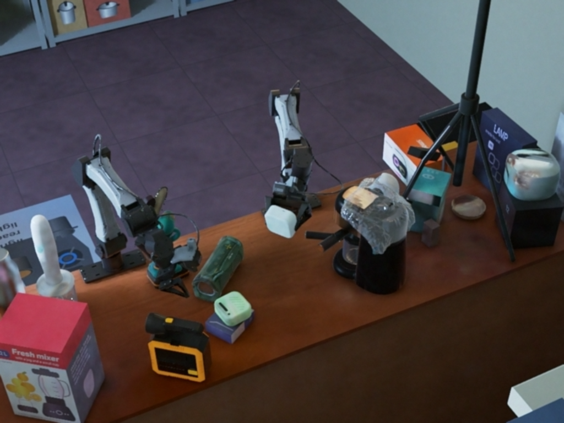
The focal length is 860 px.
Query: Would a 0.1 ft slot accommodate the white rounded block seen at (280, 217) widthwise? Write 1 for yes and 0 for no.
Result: 0
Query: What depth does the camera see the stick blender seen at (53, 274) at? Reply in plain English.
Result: Roughly 8.1 ft from the viewpoint.
